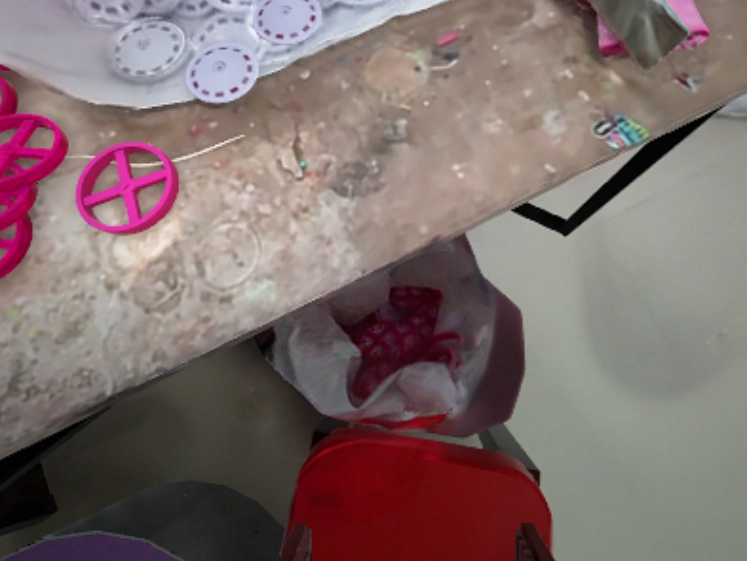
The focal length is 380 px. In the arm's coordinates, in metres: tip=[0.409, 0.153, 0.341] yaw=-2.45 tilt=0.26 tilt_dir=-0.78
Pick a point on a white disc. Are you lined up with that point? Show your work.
White disc: at (204, 75)
Where the gripper would land: (408, 410)
Gap right in the image ≈ -0.142 m
Gap up in the image ≈ 0.257 m
Image right, in the arm's axes = (cos(yaw), sin(yaw)) = (cos(-2.45), sin(-2.45)) = (-0.770, -0.638)
Image up, in the arm's axes = (-sin(yaw), cos(yaw)) = (0.638, -0.770)
Move = gap right × image right + gap up × image up = -0.142 × (-0.770, -0.638) + 0.257 × (0.638, -0.770) = (0.273, -0.107) m
Goal = tip + move = (0.409, 0.153) + (0.273, -0.107) = (0.682, 0.046) m
Length of the move = √(0.273² + (-0.107)²) = 0.293 m
Lined up (within 0.02 m)? 0.293 ≥ 0.02, so no
